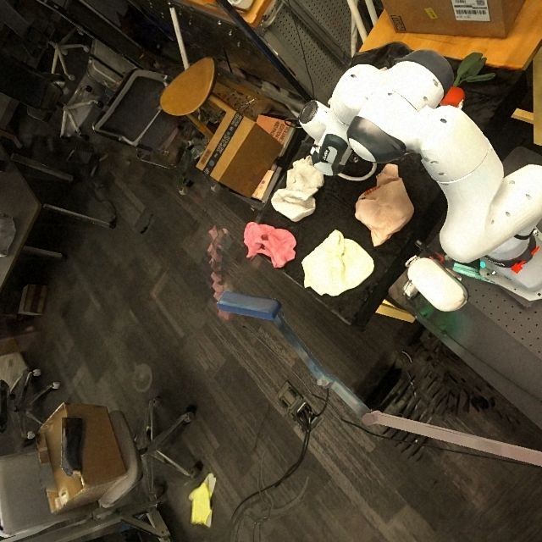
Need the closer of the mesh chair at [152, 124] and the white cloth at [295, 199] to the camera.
the white cloth
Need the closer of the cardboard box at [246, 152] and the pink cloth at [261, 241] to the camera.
the pink cloth
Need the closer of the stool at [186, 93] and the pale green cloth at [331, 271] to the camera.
the pale green cloth
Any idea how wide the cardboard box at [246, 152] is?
0.33 m
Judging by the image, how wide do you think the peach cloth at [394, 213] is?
0.18 m
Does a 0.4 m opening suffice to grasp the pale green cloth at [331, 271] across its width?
yep
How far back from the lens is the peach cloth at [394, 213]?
1.29 m
